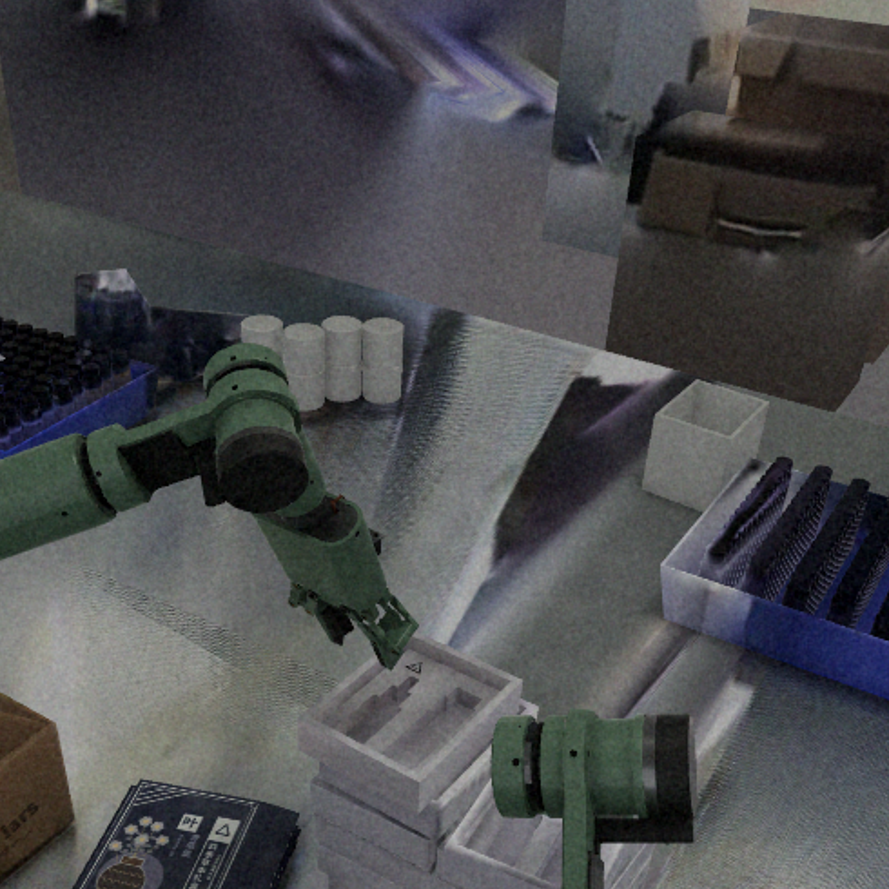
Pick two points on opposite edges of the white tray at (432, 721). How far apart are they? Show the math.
Actual span: about 14.2 cm
Edges: (360, 665), (464, 767)
Span in pixels = sqrt((464 - 360)^2 + (767 - 665)^2) = 146 px
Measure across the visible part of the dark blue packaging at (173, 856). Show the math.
Actual span: about 17.6 cm
Edges: (103, 842), (273, 877)
Span in pixels = sqrt((273 - 103)^2 + (877 - 842)^2) = 174 px
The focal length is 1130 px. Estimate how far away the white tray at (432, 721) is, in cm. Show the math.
Depth = focal length * actual span / span in pixels = 1130 * 14.2 / 146 = 109.9 cm
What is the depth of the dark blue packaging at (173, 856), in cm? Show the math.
Depth = focal length * actual span / span in pixels = 1130 * 17.6 / 174 = 114.3 cm
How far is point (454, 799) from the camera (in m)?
1.002
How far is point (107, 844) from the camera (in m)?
1.128
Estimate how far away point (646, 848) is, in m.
1.083
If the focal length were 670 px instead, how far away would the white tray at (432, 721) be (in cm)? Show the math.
Depth = focal length * actual span / span in pixels = 670 * 14.2 / 146 = 65.2 cm
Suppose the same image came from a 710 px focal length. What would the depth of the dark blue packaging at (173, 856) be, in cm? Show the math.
Depth = focal length * actual span / span in pixels = 710 * 17.6 / 174 = 71.8 cm
